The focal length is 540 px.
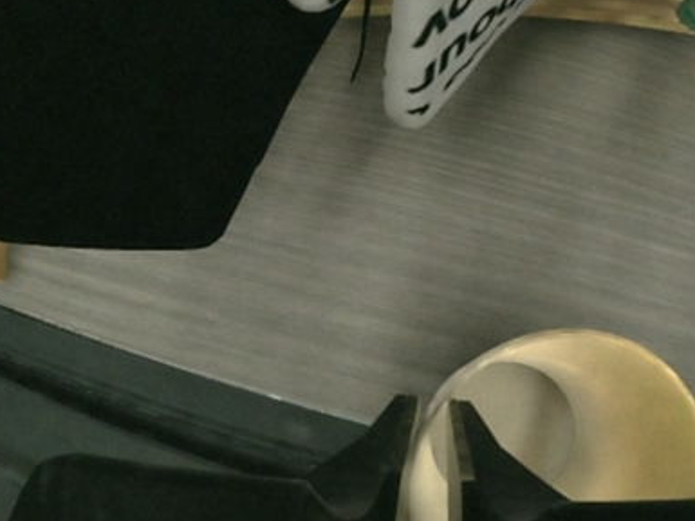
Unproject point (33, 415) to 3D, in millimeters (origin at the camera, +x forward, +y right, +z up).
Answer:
(263, -182, -82)

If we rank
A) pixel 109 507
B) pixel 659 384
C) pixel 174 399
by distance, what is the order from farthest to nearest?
1. pixel 174 399
2. pixel 659 384
3. pixel 109 507

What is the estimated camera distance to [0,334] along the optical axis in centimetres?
29.1

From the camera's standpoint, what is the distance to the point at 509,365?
0.212 m

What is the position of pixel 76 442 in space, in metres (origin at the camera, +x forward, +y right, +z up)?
(0.256, -0.150, -0.094)

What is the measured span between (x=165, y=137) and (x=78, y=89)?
28 mm

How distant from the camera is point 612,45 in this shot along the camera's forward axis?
249mm

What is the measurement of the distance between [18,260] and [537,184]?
291 mm

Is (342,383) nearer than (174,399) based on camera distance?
Yes

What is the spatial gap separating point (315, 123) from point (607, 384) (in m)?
0.184

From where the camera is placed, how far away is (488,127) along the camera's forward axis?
251 millimetres

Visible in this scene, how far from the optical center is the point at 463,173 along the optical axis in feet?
0.818

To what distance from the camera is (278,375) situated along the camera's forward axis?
248 millimetres

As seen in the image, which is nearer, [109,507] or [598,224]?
[109,507]

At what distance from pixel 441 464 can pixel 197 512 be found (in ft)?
0.648

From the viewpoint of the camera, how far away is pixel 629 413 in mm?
148

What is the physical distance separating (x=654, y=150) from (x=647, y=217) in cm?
3.7

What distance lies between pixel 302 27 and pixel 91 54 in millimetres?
72

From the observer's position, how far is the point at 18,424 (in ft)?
0.865

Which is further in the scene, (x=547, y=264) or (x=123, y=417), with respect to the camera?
(x=123, y=417)

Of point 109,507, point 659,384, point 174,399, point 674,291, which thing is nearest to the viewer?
point 109,507

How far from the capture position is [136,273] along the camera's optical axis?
26.7 cm

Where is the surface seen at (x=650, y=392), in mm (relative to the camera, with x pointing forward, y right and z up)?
(126, 82, -35)
